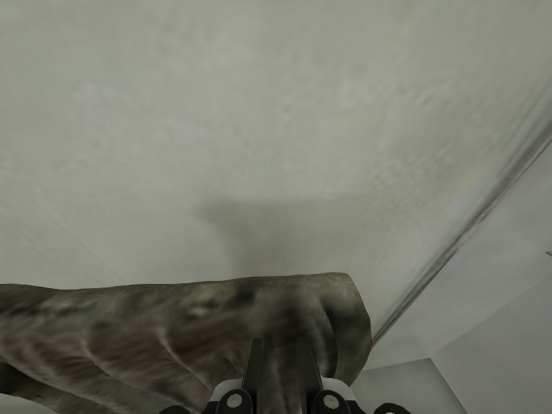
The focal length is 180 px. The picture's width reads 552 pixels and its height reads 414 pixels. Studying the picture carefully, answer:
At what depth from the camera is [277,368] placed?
119mm

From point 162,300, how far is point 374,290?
26.81 inches

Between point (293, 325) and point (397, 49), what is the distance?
34.0 centimetres

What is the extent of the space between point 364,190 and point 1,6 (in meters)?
0.501

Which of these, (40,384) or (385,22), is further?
(385,22)

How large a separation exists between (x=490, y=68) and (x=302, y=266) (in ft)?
1.587

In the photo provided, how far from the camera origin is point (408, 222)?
433 mm

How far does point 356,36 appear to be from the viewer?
0.219 metres

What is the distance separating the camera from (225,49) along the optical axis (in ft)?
0.685

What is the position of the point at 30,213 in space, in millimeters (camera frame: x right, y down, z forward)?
(-393, 10, 285)

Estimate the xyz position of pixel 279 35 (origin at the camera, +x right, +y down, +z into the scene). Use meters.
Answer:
(0.005, -0.201, 0.209)

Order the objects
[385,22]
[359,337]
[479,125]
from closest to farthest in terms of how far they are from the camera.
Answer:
[359,337], [385,22], [479,125]

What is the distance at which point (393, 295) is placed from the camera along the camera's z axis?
65.2 cm

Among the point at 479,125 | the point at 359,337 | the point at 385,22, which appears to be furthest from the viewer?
the point at 479,125

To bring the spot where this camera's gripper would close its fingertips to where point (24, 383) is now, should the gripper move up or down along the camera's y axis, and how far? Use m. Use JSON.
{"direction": "down", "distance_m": 0.061}

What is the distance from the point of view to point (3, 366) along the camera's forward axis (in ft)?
0.438

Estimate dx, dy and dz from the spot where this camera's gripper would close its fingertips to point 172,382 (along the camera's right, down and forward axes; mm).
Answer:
(-91, 61, 47)

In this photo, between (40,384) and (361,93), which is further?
(361,93)

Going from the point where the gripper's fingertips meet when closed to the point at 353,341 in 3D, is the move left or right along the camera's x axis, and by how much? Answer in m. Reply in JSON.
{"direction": "right", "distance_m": 0.048}

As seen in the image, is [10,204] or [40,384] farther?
[10,204]

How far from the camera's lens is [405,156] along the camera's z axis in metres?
0.326

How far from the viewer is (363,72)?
0.242 metres

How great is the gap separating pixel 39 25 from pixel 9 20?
0.92 inches

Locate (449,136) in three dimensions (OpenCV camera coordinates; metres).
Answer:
(0.309, -0.125, 0.317)

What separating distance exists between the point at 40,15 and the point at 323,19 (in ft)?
0.951

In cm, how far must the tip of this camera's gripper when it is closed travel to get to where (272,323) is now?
1.8

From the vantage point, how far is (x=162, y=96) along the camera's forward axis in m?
0.225
